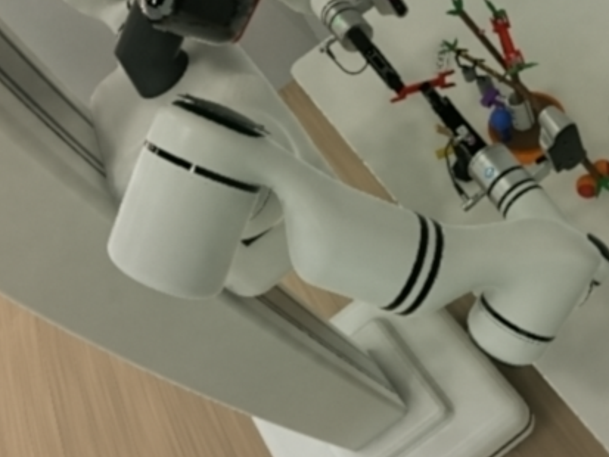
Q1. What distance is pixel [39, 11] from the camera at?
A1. 178.2cm.

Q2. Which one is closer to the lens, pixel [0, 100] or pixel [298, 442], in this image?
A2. Pixel [0, 100].

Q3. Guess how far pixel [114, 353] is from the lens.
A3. 64.1cm.

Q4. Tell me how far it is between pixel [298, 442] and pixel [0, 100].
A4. 108.6cm.

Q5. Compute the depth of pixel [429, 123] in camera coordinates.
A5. 101.9cm.

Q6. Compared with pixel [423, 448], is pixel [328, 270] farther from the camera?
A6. No.

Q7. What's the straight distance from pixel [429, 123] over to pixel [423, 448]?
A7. 67.7cm.

